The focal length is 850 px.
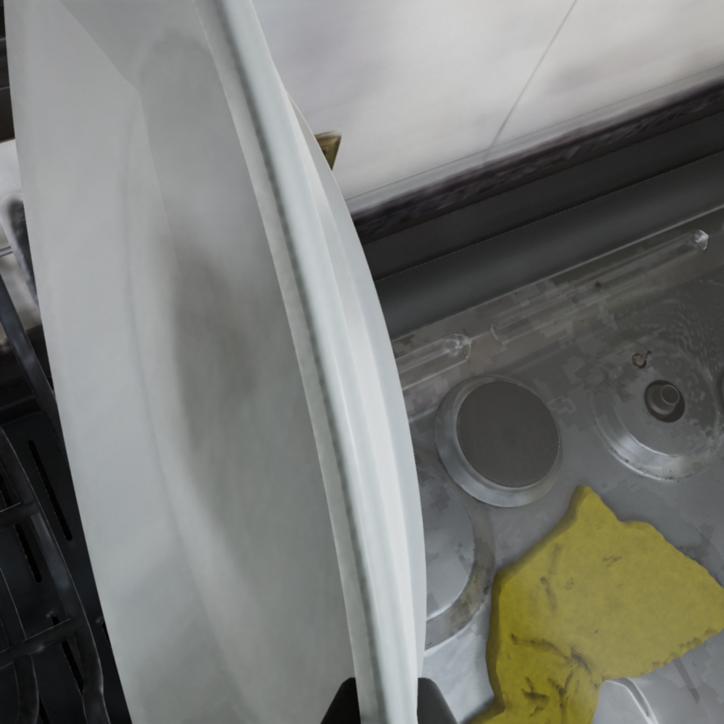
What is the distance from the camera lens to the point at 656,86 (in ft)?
2.305

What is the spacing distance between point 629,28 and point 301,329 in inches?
23.22

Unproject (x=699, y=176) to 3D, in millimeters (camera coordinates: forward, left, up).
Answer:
(691, -276, 151)

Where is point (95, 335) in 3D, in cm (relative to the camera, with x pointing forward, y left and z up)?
(26.2, 8.2, 0.8)

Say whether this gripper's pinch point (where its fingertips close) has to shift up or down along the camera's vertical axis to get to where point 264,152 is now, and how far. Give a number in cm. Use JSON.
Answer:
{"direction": "up", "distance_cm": 6.1}

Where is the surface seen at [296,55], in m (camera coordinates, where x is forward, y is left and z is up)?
(0.421, 0.032, 0.152)

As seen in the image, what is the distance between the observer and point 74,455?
0.913 ft

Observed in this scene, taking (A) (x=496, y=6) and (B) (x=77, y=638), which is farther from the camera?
(A) (x=496, y=6)

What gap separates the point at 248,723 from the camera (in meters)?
0.204

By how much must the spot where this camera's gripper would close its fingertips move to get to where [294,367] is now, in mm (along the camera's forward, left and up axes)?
(31, 14, 43)

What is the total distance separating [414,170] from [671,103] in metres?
0.285

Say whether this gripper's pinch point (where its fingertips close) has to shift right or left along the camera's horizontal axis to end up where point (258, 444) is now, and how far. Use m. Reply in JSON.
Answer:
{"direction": "left", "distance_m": 0.023}

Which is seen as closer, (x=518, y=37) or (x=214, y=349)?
(x=214, y=349)

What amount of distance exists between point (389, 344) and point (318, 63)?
354mm

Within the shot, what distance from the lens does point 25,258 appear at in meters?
0.328

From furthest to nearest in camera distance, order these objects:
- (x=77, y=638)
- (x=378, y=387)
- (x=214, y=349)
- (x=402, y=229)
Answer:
1. (x=402, y=229)
2. (x=77, y=638)
3. (x=214, y=349)
4. (x=378, y=387)

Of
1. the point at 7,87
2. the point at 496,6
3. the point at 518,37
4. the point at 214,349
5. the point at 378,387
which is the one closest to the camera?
the point at 378,387

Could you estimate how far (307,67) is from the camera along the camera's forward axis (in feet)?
1.427

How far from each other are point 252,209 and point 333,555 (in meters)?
0.058

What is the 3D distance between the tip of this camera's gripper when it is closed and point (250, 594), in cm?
8.8

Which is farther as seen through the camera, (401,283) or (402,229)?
(402,229)

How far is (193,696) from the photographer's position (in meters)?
0.229

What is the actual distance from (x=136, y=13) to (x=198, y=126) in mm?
30

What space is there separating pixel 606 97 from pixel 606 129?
58 millimetres

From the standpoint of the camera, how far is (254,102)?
6.9cm

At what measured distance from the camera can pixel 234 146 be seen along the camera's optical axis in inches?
5.59

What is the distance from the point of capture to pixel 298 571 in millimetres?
155
